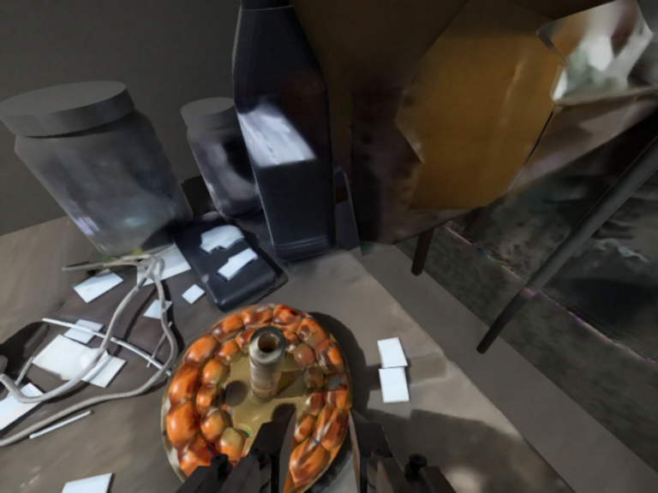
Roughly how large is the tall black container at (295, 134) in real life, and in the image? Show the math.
True size ≈ 21.7 cm
Edge pixels: (274, 4), (292, 259)
Size in the image = √((292 - 274)² + (259 - 4)²) = 256 px
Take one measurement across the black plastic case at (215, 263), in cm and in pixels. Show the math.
True size ≈ 6.5 cm
Edge pixels: (197, 276), (247, 243)
Size in the image = √((247 - 197)² + (276 - 243)²) = 60 px
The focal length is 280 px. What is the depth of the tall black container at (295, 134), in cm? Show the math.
Distance from the camera = focal length · true size / size in the image = 280 · 21.7 / 256 = 23.7 cm
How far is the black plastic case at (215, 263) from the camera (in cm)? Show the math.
Distance from the camera = focal length · true size / size in the image = 280 · 6.5 / 60 = 30.3 cm
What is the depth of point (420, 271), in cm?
149.8
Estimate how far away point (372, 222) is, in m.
0.377
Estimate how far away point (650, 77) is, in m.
0.485
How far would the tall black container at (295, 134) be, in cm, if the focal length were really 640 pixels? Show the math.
Distance from the camera = focal length · true size / size in the image = 640 · 21.7 / 256 = 54.2 cm
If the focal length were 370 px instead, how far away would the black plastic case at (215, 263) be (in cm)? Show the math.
Distance from the camera = focal length · true size / size in the image = 370 · 6.5 / 60 = 40.1 cm
